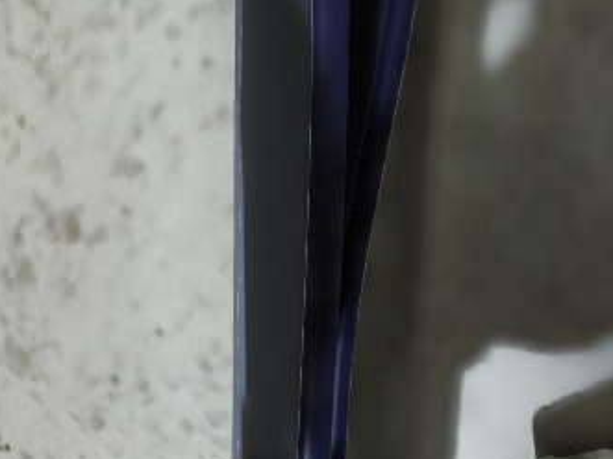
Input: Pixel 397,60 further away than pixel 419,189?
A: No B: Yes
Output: A
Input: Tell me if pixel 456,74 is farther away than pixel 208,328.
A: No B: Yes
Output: A
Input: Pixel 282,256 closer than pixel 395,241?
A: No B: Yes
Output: B
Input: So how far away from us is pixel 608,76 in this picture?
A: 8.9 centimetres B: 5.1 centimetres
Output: A
